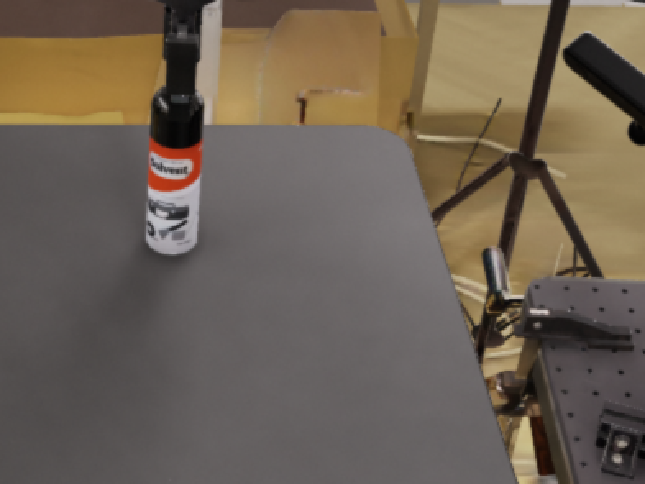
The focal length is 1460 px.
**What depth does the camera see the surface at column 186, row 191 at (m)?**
Approximately 1.45 m

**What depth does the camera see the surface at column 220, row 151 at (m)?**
Approximately 1.65 m

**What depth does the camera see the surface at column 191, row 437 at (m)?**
Approximately 1.30 m

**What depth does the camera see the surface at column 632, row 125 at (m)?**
Approximately 1.39 m

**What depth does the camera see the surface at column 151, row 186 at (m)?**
Approximately 1.45 m

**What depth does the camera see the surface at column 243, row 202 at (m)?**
Approximately 1.58 m

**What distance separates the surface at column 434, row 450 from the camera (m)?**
Approximately 1.32 m

